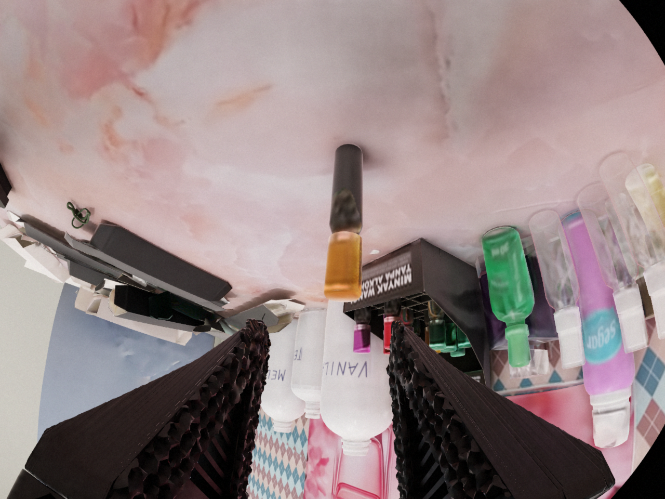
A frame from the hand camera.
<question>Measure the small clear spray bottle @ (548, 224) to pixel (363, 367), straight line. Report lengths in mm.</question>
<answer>Around 232mm.</answer>
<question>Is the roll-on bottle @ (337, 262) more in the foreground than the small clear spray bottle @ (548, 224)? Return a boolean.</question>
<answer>True</answer>
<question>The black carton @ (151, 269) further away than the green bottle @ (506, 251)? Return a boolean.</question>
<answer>True</answer>
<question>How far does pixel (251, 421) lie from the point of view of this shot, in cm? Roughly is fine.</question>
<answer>Around 8cm.</answer>
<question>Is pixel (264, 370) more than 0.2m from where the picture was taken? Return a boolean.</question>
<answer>False</answer>
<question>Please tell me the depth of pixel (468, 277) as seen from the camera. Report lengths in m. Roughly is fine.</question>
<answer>Around 0.28m.</answer>
